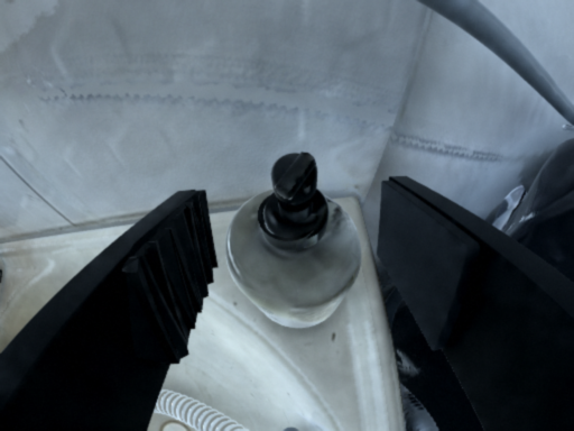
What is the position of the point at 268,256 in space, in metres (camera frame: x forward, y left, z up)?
(0.114, 0.008, -0.018)

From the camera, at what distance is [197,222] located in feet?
0.240

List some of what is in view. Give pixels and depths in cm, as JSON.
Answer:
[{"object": "soap bottle", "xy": [271, 285], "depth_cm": 11.3}, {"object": "grey hose", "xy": [492, 27], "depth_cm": 5.7}]

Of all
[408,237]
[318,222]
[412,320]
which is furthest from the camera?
[412,320]

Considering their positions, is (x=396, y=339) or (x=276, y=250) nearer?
(x=276, y=250)

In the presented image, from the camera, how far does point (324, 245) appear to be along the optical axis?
0.114 m

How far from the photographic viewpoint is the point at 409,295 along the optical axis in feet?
0.199

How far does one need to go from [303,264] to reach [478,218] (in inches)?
3.05

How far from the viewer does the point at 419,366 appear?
337mm

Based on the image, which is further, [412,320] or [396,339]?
[396,339]

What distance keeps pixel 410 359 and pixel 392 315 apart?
11.1cm

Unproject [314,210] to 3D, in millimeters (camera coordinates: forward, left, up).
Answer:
(108, -11, 2)

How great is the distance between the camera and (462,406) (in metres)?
0.212

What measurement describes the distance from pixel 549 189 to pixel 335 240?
190mm

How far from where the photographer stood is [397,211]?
6.8cm

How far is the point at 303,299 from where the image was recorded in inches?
4.47

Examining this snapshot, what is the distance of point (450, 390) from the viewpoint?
247mm

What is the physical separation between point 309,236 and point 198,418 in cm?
31.2
